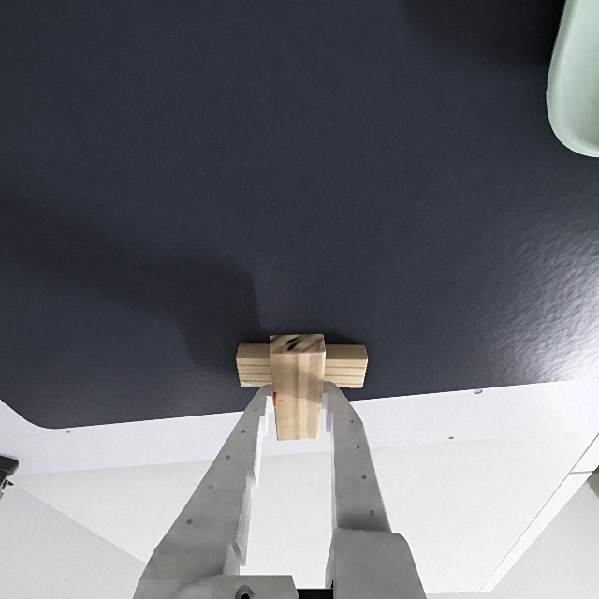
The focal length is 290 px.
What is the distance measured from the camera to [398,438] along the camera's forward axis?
0.20 m

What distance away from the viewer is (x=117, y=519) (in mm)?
314

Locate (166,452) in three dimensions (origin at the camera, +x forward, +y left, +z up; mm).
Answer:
(215, 99, -114)

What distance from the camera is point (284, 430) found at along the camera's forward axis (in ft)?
0.46

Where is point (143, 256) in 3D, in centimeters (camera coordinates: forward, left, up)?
(11.9, 6.4, 1.8)

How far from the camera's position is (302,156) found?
0.316ft

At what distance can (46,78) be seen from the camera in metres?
0.09

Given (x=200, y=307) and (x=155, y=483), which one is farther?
(x=155, y=483)

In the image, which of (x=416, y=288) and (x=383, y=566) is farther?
(x=416, y=288)

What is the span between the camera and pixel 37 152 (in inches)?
3.81

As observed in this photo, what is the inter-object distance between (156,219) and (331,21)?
0.273 ft

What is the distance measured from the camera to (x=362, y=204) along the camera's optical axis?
10.5cm

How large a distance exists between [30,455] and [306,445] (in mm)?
211

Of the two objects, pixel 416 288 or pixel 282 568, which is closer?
pixel 416 288

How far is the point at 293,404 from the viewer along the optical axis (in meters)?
0.13

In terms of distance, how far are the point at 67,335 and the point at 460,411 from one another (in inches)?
8.88

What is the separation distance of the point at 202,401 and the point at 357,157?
0.512 ft

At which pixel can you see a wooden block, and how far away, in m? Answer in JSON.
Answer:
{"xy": [301, 407], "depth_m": 0.130}
